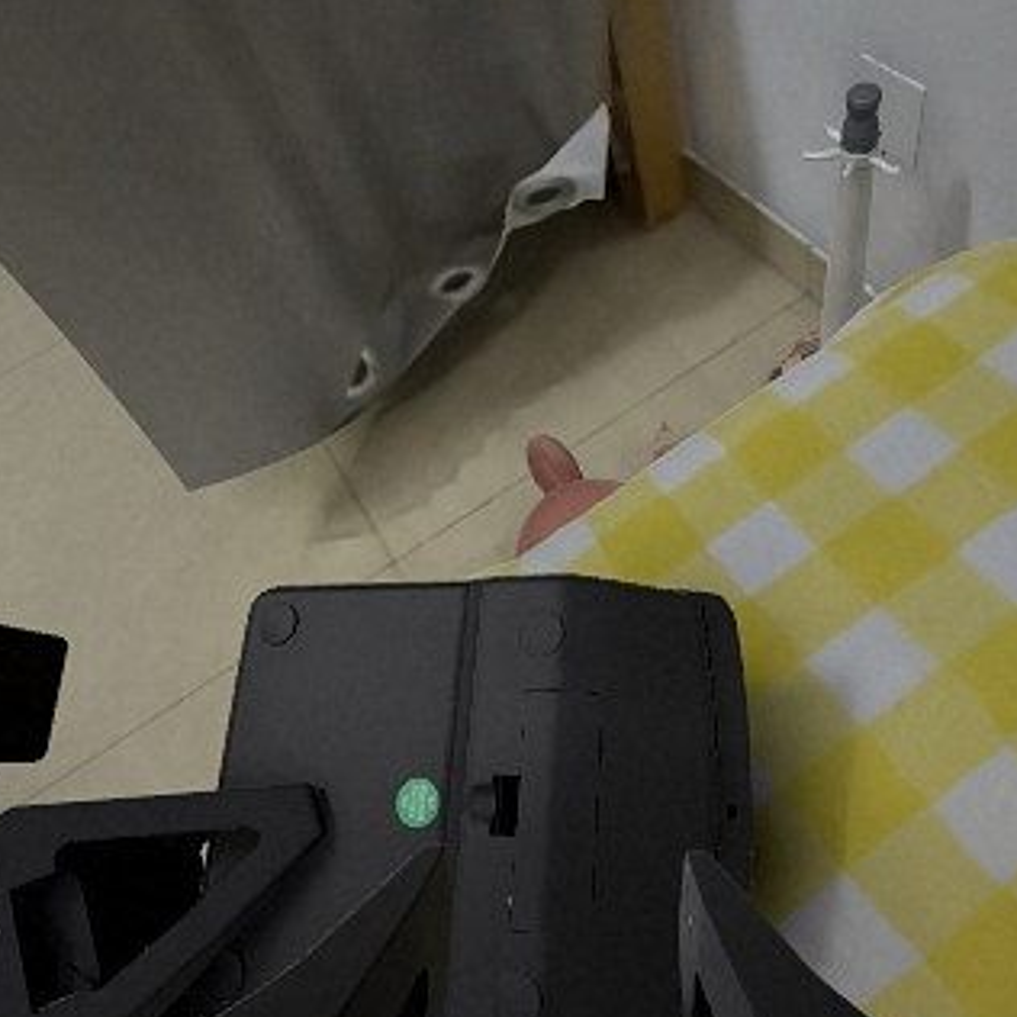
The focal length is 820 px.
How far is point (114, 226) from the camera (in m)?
0.823
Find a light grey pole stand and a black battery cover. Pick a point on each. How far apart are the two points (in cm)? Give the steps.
Light grey pole stand: at (844, 304), depth ≈ 89.7 cm
Black battery cover: at (545, 905), depth ≈ 18.8 cm
Offset across the image ≈ 44.0 cm
Depth offset = 89.7 - 18.8 = 70.9 cm
Distance = sqrt(offset across the image^2 + depth offset^2) = sqrt(44.0^2 + 70.9^2) = 83.4 cm
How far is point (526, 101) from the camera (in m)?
0.961
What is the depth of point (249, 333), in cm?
92.2
